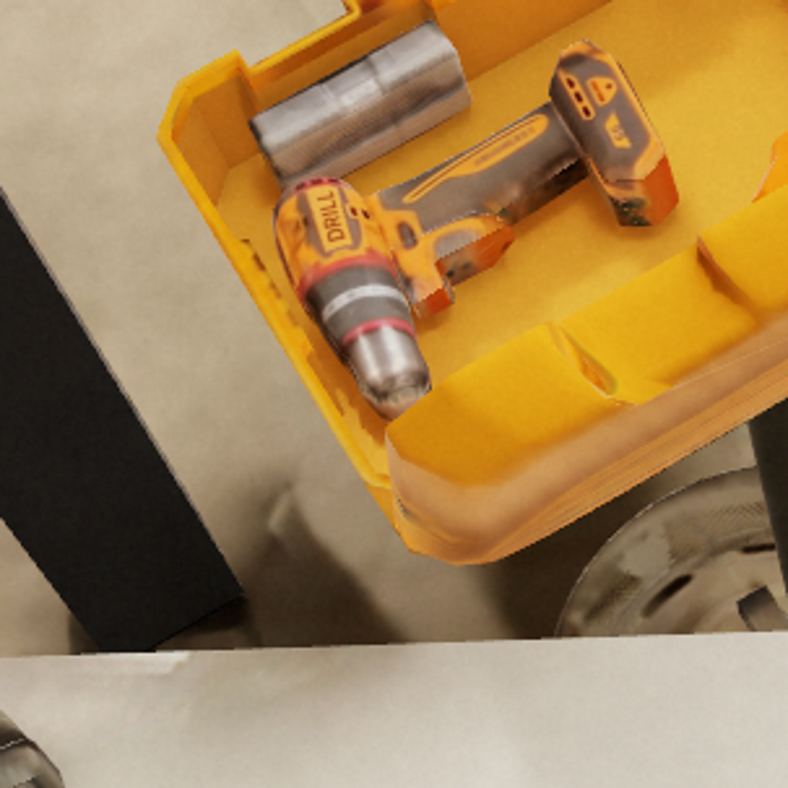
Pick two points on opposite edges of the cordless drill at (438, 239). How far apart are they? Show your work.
Actual span ≈ 21.5 cm
Edges: (312, 323), (641, 104)
Apparent span = √((641 − 312)² + (323 − 104)²) = 395 px
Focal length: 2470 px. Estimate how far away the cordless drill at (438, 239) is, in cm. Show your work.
Distance = focal length × actual span ÷ apparent span = 2470 × 21.5 ÷ 395 = 134.4 cm
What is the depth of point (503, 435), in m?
0.894
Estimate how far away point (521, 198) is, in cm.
136.6
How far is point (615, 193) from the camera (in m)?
1.346
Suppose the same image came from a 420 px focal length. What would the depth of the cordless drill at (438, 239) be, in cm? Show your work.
Distance = focal length × actual span ÷ apparent span = 420 × 21.5 ÷ 395 = 22.9 cm
